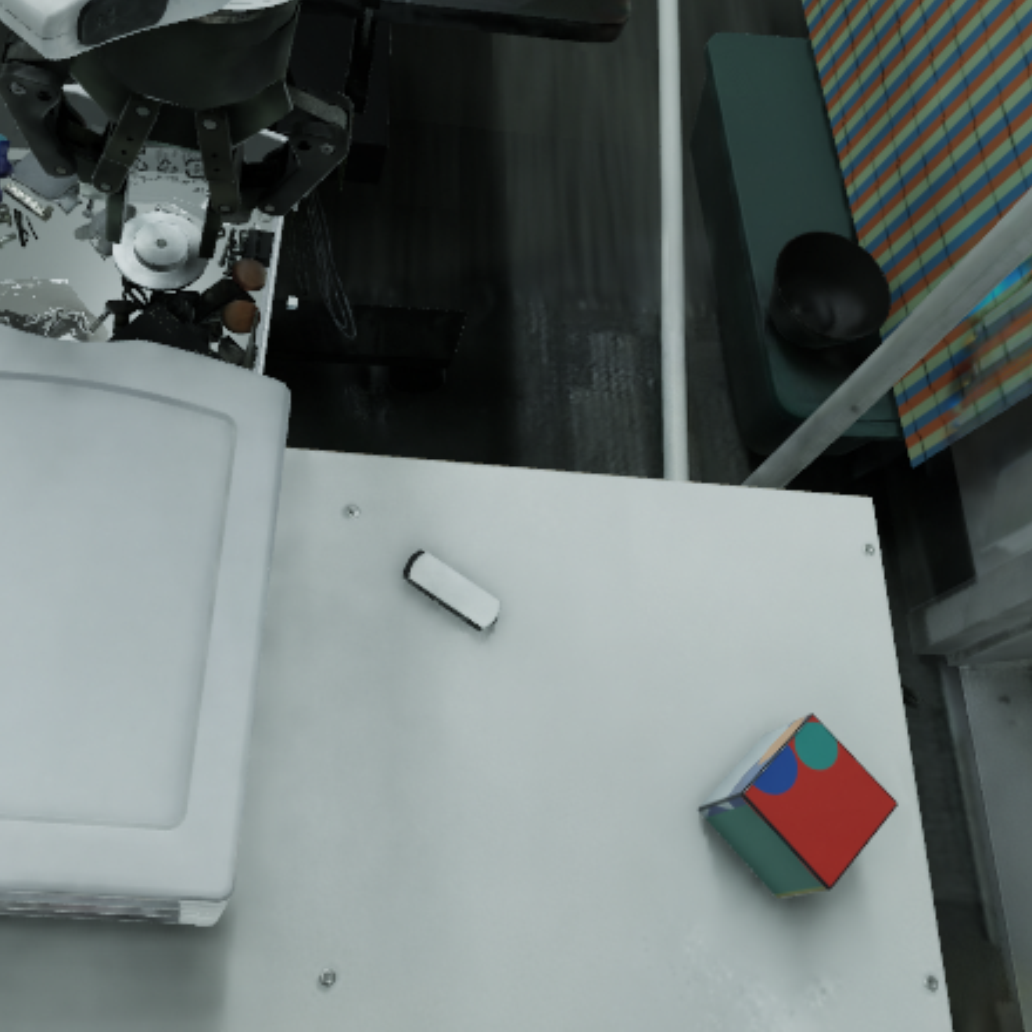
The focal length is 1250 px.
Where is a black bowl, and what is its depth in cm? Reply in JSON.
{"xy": [817, 280], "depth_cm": 159.5}
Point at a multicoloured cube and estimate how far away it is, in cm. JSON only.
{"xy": [779, 831], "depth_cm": 58.1}
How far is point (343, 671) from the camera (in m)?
0.630
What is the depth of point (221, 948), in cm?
56.4
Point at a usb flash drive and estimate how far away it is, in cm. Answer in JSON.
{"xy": [463, 594], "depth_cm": 65.2}
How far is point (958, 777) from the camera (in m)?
1.565
